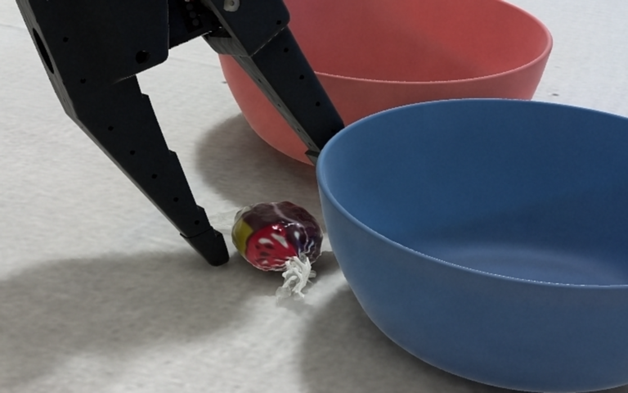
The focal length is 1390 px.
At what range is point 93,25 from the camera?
39.1cm

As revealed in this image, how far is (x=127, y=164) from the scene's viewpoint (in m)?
0.411

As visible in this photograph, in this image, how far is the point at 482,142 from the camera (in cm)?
45.1

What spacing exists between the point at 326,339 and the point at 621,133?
0.121 metres

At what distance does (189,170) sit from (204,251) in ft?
0.252

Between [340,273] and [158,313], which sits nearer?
[158,313]

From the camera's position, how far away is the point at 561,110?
1.467 ft

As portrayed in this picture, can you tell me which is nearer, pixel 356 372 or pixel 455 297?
pixel 455 297

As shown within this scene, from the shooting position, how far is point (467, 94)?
0.466 metres

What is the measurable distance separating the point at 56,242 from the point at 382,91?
0.117 m

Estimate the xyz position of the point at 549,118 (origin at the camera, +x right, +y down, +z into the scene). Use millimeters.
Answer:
(76, -25, 448)

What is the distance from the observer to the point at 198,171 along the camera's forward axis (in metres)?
0.497

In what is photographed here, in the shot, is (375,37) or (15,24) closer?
(375,37)

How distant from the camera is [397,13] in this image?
1.876 feet

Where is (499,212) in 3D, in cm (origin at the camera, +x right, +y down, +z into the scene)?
(6.0, 0.5, 45.2)

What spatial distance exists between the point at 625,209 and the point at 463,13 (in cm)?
14.9

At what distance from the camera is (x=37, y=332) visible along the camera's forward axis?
39.1 centimetres
